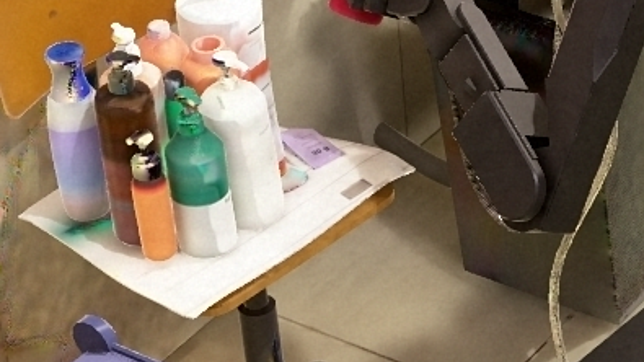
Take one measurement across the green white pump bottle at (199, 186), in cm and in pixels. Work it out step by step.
Real size ~ 17.0 cm
Edges: (192, 135), (210, 257)
Size in the image = sqrt((210 - 192)**2 + (257 - 135)**2) = 123 px
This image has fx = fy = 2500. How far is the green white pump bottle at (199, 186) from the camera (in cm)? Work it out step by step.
Distance = focal length * real size / size in the image = 2500 * 17.0 / 123 = 345.5 cm
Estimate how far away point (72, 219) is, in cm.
338.6
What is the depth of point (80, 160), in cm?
330.7
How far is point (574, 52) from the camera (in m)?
3.000
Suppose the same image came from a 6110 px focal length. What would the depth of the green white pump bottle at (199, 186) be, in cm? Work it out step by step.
Distance = focal length * real size / size in the image = 6110 * 17.0 / 123 = 844.5 cm
